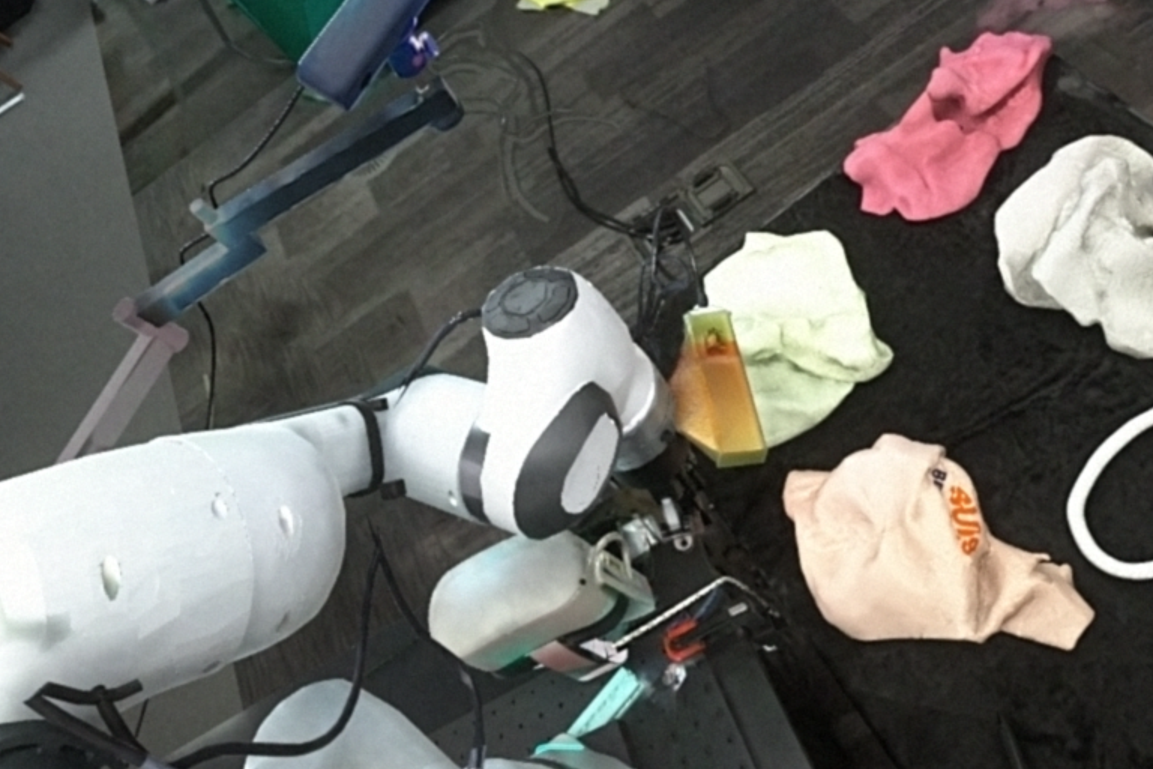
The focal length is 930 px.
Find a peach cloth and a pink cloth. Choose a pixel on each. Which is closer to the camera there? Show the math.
Peach cloth: pixel (870, 577), depth ~ 83.2 cm
Pink cloth: pixel (951, 167), depth ~ 101.5 cm
Comparison: 83.2 < 101.5
Answer: peach cloth
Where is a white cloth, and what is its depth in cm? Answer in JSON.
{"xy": [1092, 253], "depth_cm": 85.1}
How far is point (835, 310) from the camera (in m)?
1.003
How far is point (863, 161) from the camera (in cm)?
104.6
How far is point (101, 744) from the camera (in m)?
0.326
